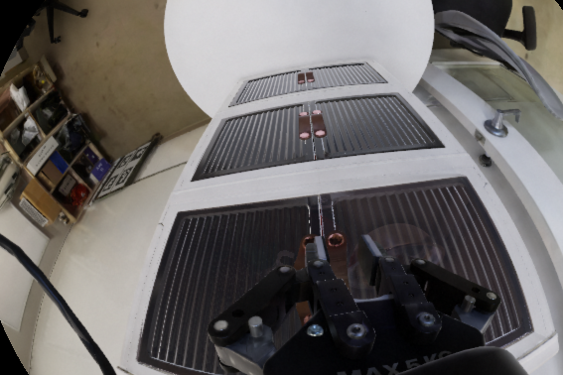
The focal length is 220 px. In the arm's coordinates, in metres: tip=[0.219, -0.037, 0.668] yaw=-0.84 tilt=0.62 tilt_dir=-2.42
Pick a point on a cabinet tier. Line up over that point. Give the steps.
Cabinet tier: at (410, 125)
Spot straight below the gripper: (306, 52)
Offset right in the image ≈ 0.157 m
Offset up in the image ≈ -0.018 m
Image right, in the arm's axes = (cos(yaw), sin(yaw)) = (cos(-0.84), sin(-0.84)) = (0.667, -0.745)
Image up, in the arm's axes = (-sin(yaw), cos(yaw)) = (0.745, 0.667)
Move = offset right × image right + offset up × image up = 0.157 × (0.667, -0.745) + (-0.018) × (0.745, 0.667) = (0.091, -0.129) m
New position = tip + move = (0.219, -0.037) + (0.091, -0.129) = (0.310, -0.166) m
Distance to move = √(0.091² + (-0.129)²) = 0.158 m
Lined up before moving (within 0.02 m)? 0.158 ≥ 0.02, so no
